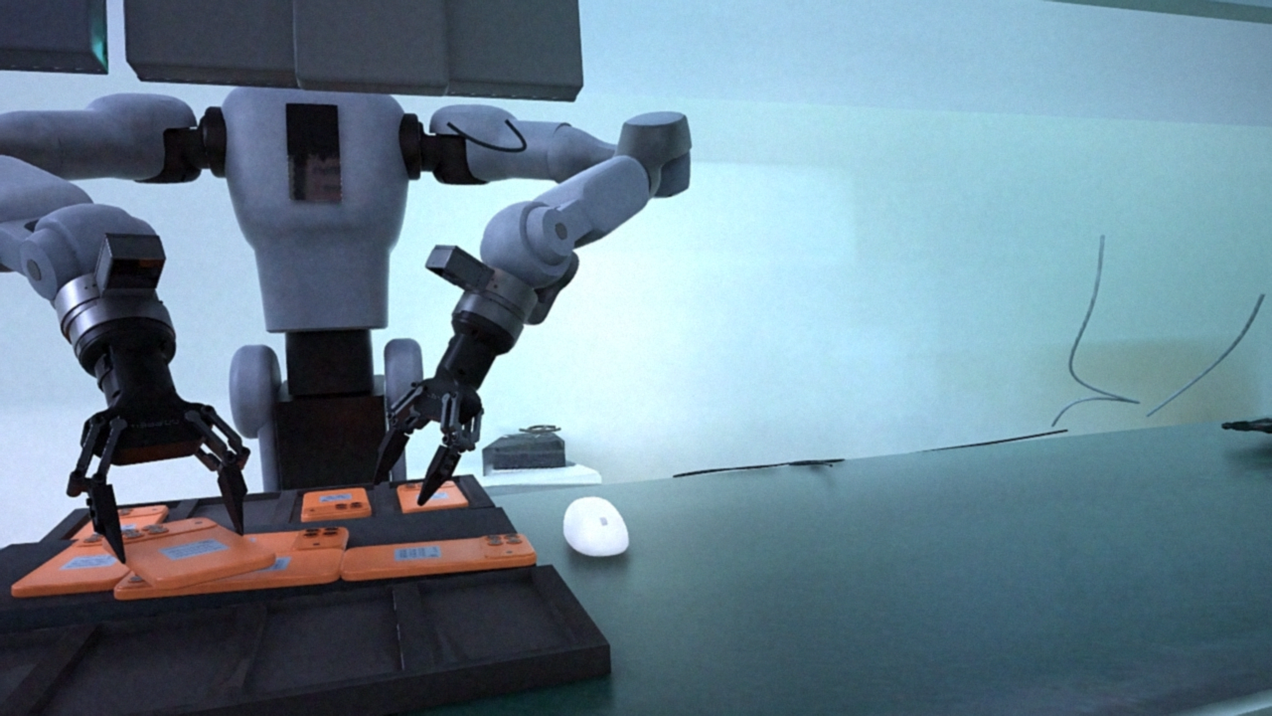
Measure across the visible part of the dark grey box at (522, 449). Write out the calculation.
True size ≈ 21.6 cm
Opposite edges: (482, 454), (564, 444)
Apparent size = √((564 − 482)² + (454 − 444)²) = 83 px
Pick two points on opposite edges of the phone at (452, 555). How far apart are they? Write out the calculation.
True size ≈ 16.1 cm
Opposite edges: (341, 565), (533, 548)
Apparent size = √((533 − 341)² + (565 − 548)²) = 193 px
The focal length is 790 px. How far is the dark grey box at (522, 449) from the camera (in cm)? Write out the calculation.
Depth = focal length × true size / apparent size = 790 × 21.6 / 83 = 205.6 cm
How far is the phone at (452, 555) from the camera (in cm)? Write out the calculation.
Depth = focal length × true size / apparent size = 790 × 16.1 / 193 = 65.9 cm
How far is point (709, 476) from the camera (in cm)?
117.6
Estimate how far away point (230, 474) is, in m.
0.64
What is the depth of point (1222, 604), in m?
0.59
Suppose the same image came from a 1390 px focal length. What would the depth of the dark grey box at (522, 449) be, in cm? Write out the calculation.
Depth = focal length × true size / apparent size = 1390 × 21.6 / 83 = 361.7 cm
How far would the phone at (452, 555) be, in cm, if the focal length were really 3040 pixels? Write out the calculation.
Depth = focal length × true size / apparent size = 3040 × 16.1 / 193 = 253.6 cm
